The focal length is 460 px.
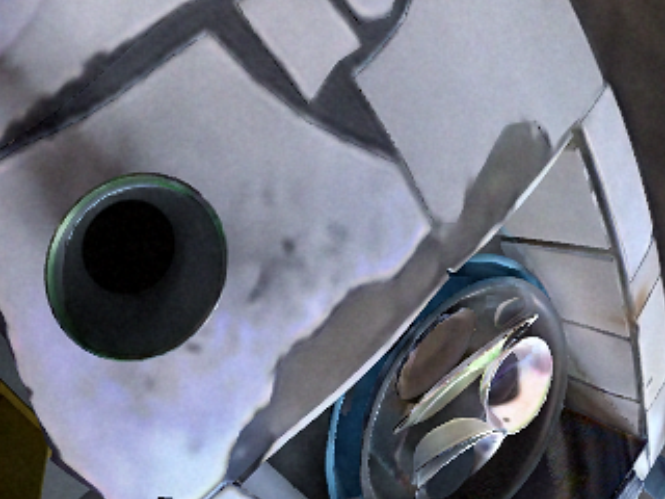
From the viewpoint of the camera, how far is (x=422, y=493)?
570 mm

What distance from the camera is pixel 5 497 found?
1.586 feet

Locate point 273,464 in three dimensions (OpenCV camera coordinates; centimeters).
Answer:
(-6.7, 26.0, 51.4)

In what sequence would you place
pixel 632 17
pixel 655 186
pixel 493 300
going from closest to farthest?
pixel 632 17 → pixel 655 186 → pixel 493 300

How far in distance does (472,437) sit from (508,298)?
195 mm

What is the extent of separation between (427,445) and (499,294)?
8.67 inches

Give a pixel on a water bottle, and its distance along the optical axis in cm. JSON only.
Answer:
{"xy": [657, 483], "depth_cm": 66.7}

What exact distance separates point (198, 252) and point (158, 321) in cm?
3.4

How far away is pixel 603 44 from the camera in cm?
41.5

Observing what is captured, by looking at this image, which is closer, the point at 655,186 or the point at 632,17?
the point at 632,17

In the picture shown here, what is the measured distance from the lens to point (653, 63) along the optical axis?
1.248 ft

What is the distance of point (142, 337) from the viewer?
16.1 cm

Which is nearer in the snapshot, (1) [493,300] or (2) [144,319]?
(2) [144,319]

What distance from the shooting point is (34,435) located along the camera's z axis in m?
0.708

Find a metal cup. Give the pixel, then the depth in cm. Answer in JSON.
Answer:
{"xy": [146, 290], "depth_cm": 23.4}

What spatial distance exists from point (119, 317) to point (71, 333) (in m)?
0.057

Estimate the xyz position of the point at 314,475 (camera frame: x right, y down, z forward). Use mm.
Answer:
(-17, 288, 543)

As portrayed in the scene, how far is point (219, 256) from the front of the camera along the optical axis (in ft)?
0.524

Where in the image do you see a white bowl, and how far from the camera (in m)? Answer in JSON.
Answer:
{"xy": [520, 381], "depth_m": 0.675}

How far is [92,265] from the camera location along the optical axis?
8.90 inches
